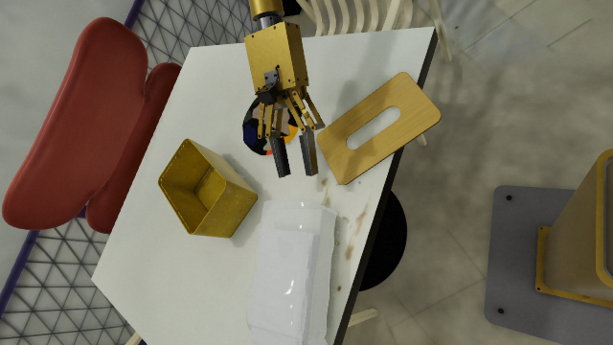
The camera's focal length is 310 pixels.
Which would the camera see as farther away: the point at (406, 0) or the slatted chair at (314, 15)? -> The slatted chair at (314, 15).
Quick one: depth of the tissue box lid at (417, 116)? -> 51.1 centimeters.
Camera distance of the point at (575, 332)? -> 83.8 centimeters.
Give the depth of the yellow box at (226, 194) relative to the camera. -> 57.9 centimeters.
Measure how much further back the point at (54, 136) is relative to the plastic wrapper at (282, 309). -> 35.4 centimeters.
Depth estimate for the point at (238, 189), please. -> 60.1 centimeters.
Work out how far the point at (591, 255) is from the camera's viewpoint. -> 35.8 centimeters.
